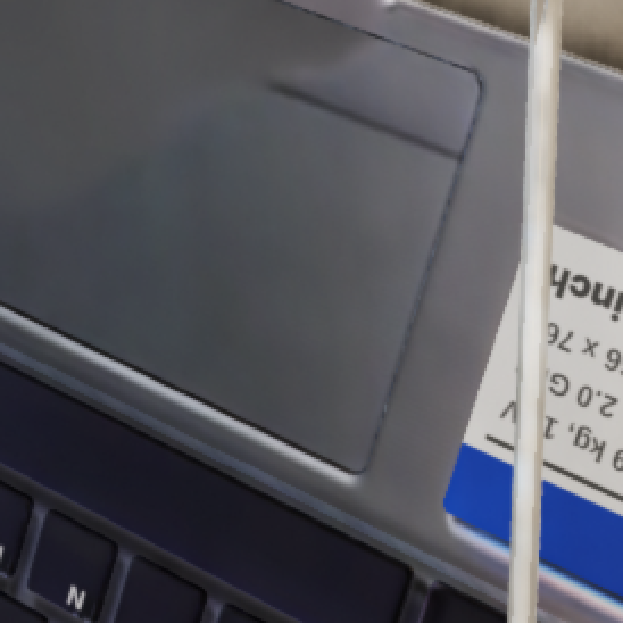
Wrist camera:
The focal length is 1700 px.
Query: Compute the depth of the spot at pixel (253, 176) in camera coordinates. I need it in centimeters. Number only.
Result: 28.5
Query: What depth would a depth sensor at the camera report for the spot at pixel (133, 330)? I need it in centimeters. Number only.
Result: 30.0
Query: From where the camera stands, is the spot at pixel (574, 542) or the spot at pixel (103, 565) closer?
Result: spot at pixel (574, 542)
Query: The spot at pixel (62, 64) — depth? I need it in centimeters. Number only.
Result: 30.1
